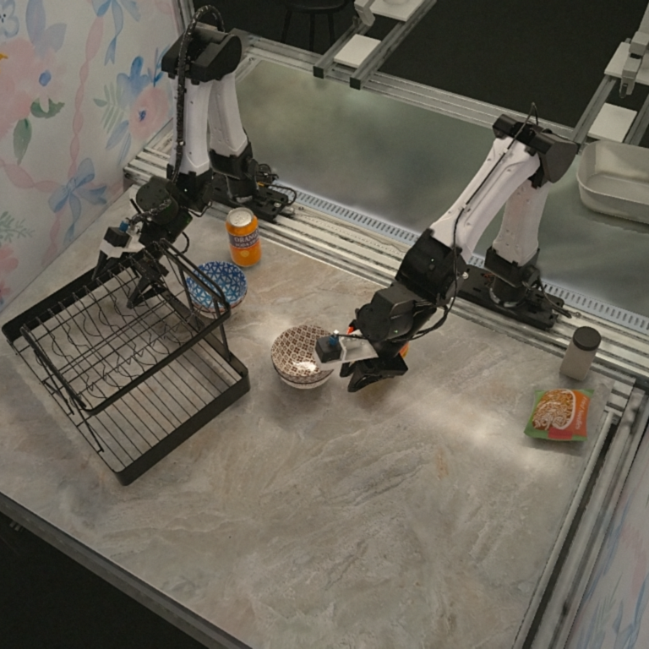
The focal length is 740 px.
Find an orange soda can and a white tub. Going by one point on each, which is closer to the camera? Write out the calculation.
Orange soda can: pixel (240, 230), depth ~ 144.4 cm
White tub: pixel (605, 188), depth ~ 160.3 cm
Comparison: 144.4 < 160.3
Closer to the camera: orange soda can
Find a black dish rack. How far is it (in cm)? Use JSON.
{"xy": [58, 304], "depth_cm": 117.4}
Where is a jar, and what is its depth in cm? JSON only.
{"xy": [570, 366], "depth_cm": 130.4}
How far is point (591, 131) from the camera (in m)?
1.68
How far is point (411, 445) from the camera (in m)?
1.26
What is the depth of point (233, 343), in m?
1.42
